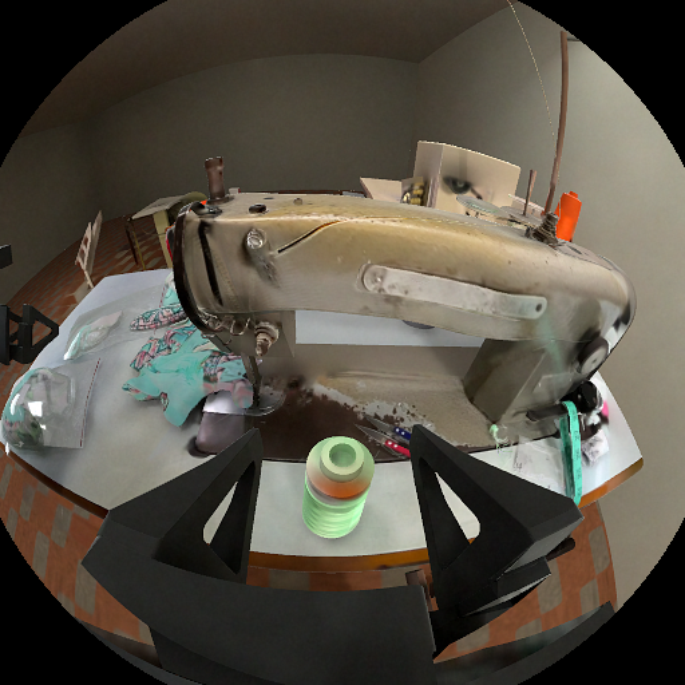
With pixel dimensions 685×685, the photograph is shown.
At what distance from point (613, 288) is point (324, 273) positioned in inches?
10.17

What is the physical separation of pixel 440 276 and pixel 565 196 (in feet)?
1.94

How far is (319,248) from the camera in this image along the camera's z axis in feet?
0.51

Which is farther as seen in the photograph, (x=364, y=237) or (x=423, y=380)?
(x=423, y=380)

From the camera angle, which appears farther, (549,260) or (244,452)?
(549,260)

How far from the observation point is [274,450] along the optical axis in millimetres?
259

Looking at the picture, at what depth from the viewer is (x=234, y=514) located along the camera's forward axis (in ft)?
0.27

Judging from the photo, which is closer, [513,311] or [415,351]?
[513,311]

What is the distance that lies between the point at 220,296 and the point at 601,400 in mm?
464

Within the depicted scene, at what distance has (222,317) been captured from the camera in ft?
0.63

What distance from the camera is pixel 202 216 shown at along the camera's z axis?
0.466ft

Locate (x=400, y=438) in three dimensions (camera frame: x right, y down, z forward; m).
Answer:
(0.064, 0.105, 0.273)

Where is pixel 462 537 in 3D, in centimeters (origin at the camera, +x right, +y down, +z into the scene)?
(4.5, 7.4, 7.4)

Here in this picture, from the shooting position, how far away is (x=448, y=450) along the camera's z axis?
0.08 meters

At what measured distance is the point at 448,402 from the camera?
1.024 feet

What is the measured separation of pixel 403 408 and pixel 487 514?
0.26 meters

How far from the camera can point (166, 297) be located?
43.1 centimetres
